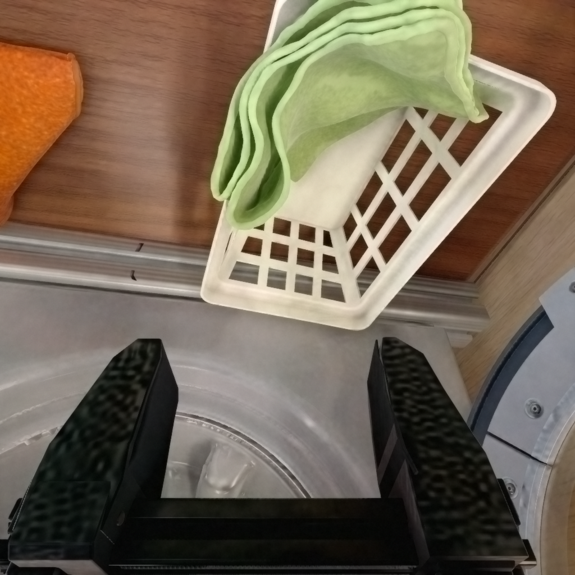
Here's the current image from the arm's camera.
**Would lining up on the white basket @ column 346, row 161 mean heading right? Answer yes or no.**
Yes.

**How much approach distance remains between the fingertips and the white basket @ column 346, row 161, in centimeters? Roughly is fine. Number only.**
14

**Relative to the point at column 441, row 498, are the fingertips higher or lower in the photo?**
Higher.

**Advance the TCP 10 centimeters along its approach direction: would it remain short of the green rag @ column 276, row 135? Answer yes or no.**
No.

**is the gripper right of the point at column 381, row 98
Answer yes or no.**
No.

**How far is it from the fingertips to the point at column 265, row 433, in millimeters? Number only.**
134

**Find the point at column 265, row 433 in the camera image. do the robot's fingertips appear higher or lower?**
Higher.

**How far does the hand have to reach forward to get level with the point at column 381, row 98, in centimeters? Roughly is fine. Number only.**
9

